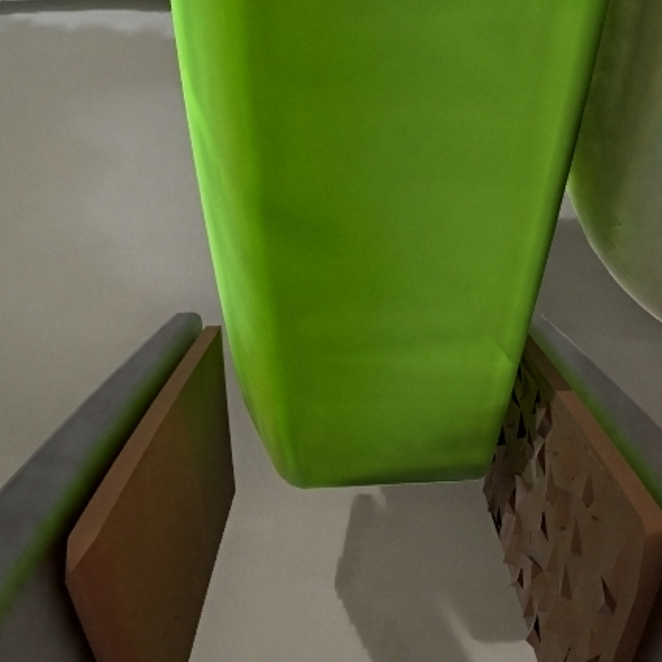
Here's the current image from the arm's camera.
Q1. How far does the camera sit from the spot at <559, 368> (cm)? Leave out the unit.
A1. 6.4

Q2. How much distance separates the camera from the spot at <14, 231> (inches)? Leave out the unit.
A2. 4.9

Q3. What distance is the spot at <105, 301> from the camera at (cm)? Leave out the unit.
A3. 12.5

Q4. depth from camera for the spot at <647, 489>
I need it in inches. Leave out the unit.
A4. 1.6

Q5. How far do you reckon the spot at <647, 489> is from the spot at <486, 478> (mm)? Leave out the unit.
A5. 45

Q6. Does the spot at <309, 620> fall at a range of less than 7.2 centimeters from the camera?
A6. no

